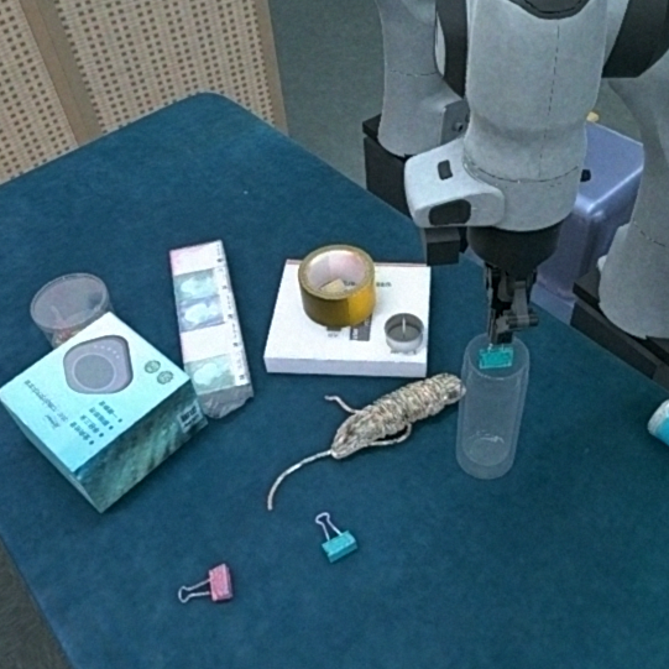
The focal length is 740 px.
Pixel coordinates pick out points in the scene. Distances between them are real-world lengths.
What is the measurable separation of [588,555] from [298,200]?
69.4 cm

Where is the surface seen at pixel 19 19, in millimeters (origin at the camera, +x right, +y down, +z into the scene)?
(-660, -660, 1556)

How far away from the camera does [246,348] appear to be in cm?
100.2

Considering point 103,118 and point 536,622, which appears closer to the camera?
point 536,622

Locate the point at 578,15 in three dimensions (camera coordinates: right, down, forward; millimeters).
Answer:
(144, -189, 437)

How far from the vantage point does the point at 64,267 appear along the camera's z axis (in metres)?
1.139

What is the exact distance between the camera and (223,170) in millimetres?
1269

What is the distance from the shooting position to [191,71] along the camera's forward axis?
182.0 centimetres

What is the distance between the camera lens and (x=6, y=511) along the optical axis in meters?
0.869

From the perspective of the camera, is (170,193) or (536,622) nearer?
(536,622)

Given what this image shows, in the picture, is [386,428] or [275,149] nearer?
[386,428]

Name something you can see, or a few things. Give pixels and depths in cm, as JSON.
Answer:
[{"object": "teal box", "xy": [102, 376], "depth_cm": 86.8}, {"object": "white box", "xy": [286, 346], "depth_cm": 95.6}, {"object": "tape roll", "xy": [341, 308], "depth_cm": 94.1}]

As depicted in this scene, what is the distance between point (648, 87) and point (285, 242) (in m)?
0.566

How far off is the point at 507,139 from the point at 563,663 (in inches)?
19.77

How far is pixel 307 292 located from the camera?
0.941 m

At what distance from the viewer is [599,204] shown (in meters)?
1.089

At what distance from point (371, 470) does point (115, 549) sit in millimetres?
299

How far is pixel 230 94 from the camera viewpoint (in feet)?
6.268
